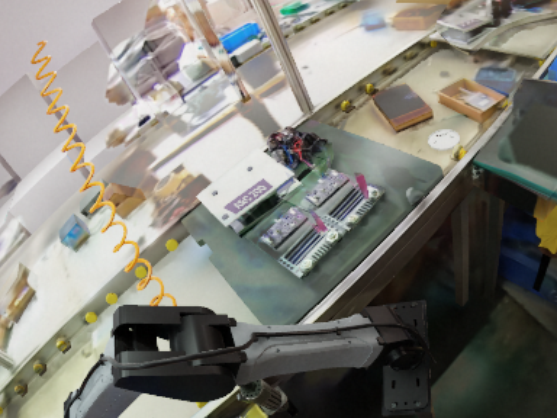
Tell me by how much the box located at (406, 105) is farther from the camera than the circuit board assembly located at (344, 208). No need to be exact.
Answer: It's 0.30 meters deeper.
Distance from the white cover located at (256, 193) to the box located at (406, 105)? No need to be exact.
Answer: About 0.61 meters, straight-line.
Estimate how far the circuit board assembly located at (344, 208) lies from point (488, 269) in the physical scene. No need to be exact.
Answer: ~0.68 meters
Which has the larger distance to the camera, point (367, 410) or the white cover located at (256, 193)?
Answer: Point (367, 410) is deeper.
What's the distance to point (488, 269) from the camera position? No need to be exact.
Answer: 1.10 meters from the camera.
